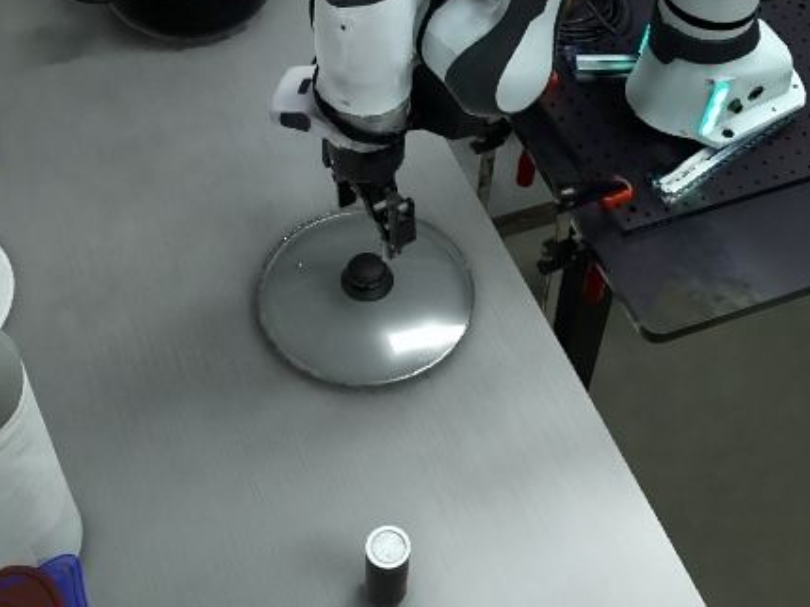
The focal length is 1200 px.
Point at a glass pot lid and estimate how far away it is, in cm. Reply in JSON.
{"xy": [341, 310], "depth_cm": 132.1}
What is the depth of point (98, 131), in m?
1.515
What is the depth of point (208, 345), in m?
1.317
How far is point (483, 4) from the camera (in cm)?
104.4
